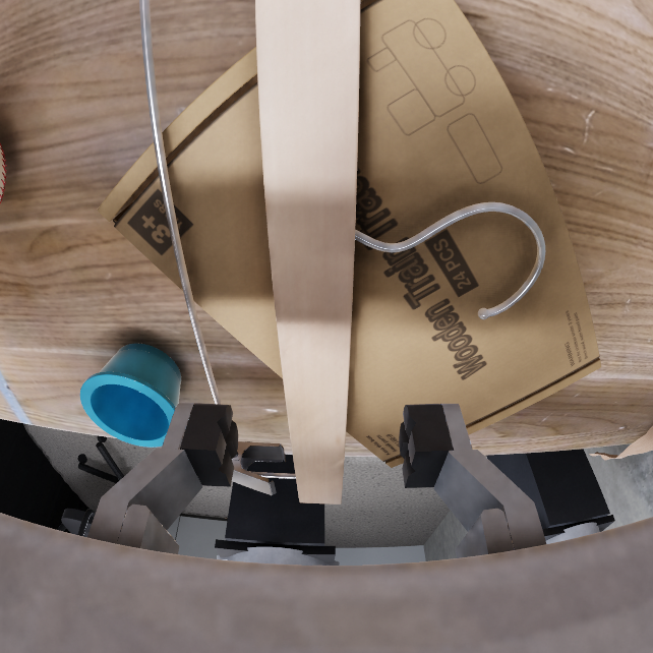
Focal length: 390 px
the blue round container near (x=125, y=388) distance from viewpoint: 269 mm
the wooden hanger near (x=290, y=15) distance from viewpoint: 80 mm
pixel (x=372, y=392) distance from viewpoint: 184 mm
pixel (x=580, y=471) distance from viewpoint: 562 mm
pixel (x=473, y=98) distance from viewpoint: 104 mm
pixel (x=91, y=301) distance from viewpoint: 227 mm
